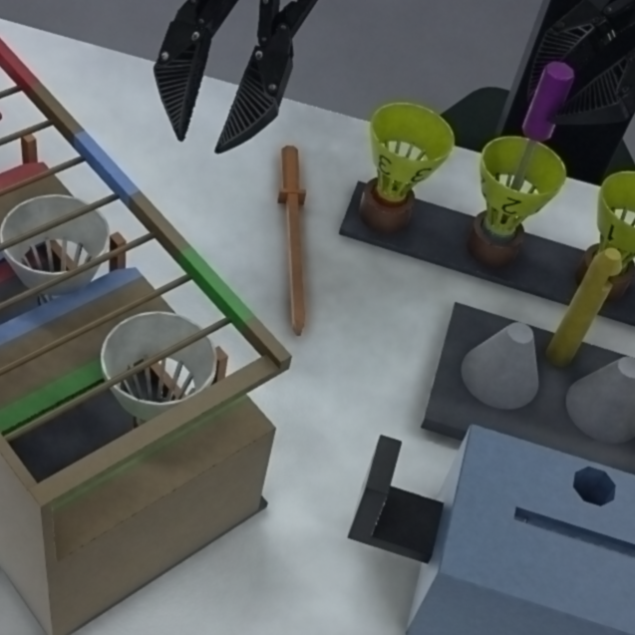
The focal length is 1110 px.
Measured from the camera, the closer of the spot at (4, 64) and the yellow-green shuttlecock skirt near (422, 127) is the spot at (4, 64).
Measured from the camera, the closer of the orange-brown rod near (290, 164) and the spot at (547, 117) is the spot at (547, 117).
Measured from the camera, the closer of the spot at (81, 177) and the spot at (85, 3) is the spot at (81, 177).
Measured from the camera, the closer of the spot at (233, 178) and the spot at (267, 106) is the spot at (267, 106).
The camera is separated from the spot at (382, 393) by 82 centimeters.
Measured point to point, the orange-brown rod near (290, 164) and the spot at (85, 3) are 150 centimeters apart.
